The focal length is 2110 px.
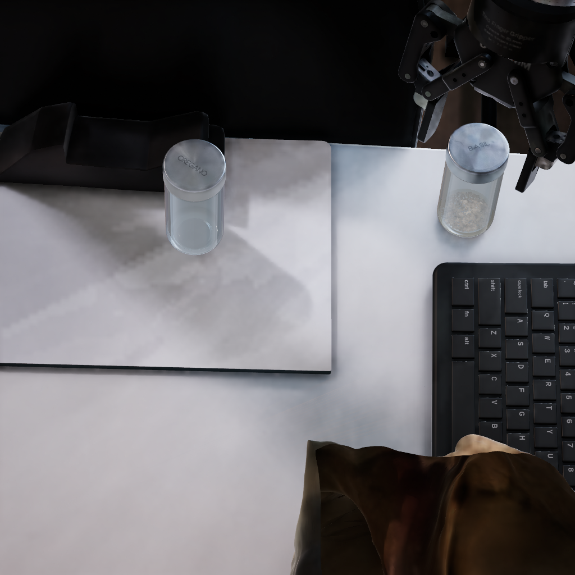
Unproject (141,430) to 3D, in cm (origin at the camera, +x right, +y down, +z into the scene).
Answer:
(-10.2, 10.0, 147.4)

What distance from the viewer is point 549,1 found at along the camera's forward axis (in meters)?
1.37

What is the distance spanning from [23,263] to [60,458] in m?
0.16

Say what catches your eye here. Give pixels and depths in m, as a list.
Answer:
- glass spice jar (466, 208): 1.526 m

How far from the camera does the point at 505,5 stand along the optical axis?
1385 millimetres

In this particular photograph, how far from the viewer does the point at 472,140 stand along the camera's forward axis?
4.918ft

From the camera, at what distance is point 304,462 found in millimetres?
1466

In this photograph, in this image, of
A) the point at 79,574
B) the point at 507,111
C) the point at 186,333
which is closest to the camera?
the point at 79,574

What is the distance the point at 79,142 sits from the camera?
155.3cm

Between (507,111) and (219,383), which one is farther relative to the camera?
(507,111)

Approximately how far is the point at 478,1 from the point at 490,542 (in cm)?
36.1

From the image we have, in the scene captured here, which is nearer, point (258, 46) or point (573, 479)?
point (573, 479)

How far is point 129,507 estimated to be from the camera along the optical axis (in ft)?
4.74

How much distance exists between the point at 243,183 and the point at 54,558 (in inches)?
12.87

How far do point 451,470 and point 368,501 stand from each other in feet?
0.19

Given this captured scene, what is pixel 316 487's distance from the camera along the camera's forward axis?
131.3cm

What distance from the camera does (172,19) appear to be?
153.8 centimetres

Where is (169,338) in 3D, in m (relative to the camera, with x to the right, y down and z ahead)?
(-0.084, 0.037, 1.506)
